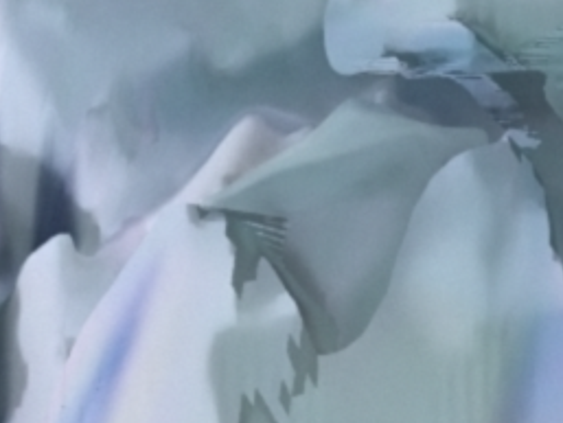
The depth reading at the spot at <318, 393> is 18.0cm.
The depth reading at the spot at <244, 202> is 19.3cm.
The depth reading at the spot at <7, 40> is 23.5cm.
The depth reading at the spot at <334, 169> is 18.8cm.
